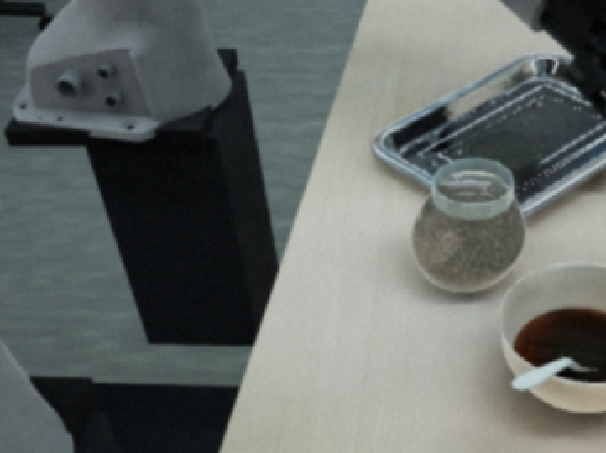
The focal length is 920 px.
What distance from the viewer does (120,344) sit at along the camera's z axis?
175.4 cm

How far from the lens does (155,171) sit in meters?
0.987

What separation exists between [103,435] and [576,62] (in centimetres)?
47.4

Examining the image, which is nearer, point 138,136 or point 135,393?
point 138,136

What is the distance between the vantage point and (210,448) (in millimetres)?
1272

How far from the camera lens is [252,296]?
1.093m

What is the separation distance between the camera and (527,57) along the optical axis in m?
0.972

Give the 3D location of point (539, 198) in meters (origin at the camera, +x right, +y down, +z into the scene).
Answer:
(0.202, -0.024, 0.777)

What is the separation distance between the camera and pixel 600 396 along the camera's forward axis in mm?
566

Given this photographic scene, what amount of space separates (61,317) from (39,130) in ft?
3.082

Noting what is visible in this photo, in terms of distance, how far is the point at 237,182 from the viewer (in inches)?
40.44

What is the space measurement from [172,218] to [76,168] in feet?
4.268

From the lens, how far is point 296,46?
264.3 cm

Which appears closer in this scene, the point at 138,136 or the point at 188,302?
the point at 138,136

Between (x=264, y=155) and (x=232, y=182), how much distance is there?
1215mm

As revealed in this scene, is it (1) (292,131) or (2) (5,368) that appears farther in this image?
(1) (292,131)

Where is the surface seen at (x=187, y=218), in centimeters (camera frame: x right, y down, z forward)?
(-12.5, -0.8, 102.0)
